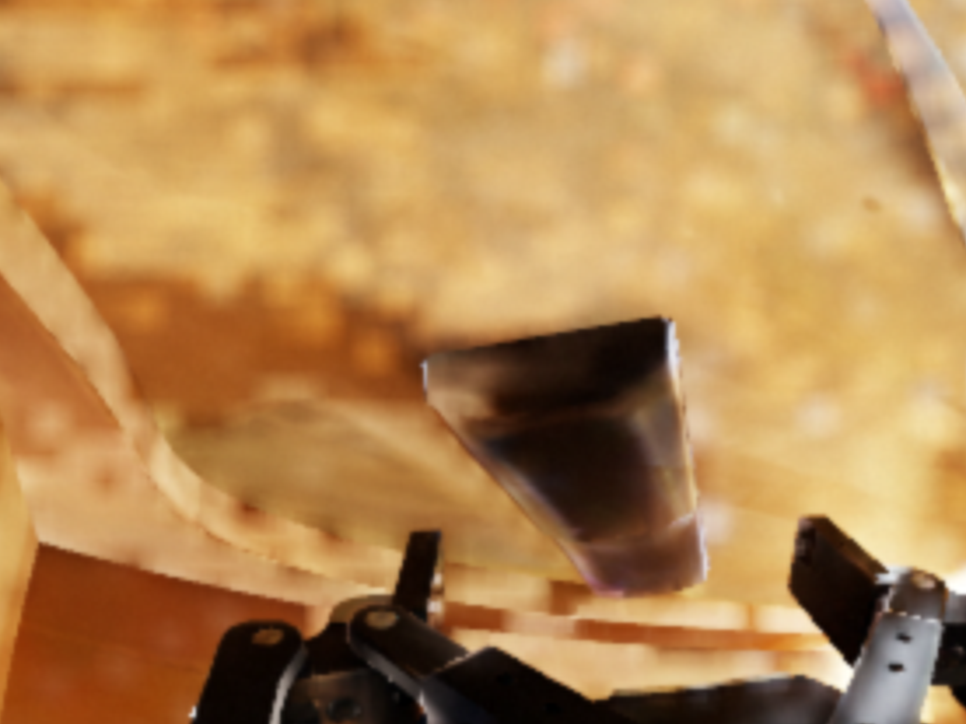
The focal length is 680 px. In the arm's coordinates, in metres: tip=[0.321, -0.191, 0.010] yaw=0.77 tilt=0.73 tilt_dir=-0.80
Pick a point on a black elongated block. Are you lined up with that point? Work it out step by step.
Black elongated block: pixel (607, 463)
Spot straight below the gripper: (606, 458)
Gap right in the picture ≈ 0.001 m
Gap up in the picture ≈ -0.004 m
Picture right, in the arm's axes = (cos(yaw), sin(yaw)) = (cos(0.77), sin(0.77)) = (0.718, 0.696)
Picture up, in the arm's axes = (-sin(yaw), cos(yaw)) = (-0.696, 0.718)
Move = gap right × picture right + gap up × picture up = 0.001 × (0.718, 0.696) + (-0.004) × (-0.696, 0.718) = (0.004, -0.002) m
Target = tip + move = (0.321, -0.191) + (0.004, -0.002) = (0.325, -0.193) m
Distance to move = √(0.004² + (-0.002)²) = 0.004 m
Lined up (within 0.02 m)? 0.004 < 0.02, so yes
